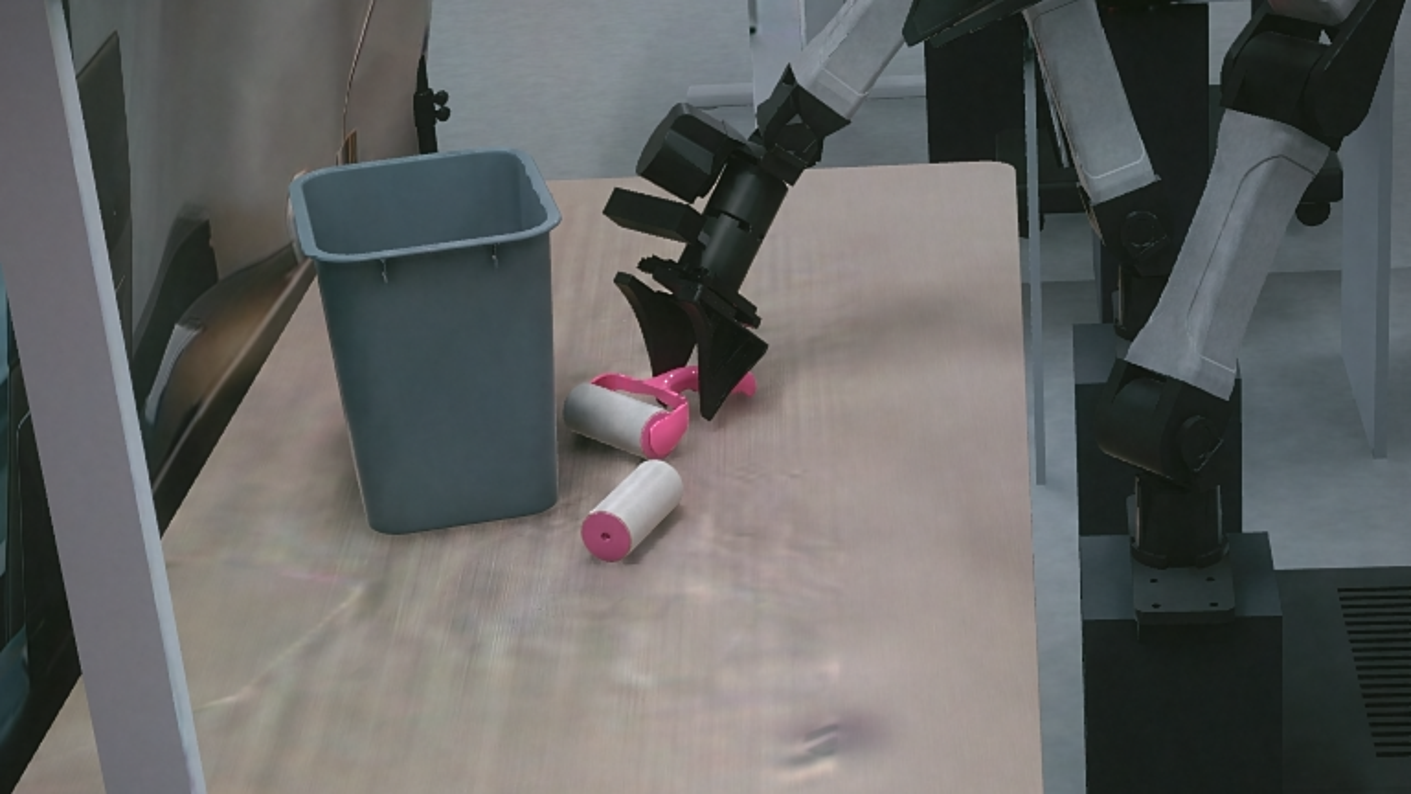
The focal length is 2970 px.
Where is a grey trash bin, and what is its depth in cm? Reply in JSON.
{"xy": [438, 333], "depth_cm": 226.7}
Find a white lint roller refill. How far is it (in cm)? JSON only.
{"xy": [616, 532], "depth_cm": 224.9}
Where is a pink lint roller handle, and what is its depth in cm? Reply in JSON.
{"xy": [664, 438], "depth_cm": 242.4}
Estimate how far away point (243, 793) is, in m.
1.974
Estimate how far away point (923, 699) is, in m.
2.024
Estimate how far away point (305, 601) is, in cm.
223.8
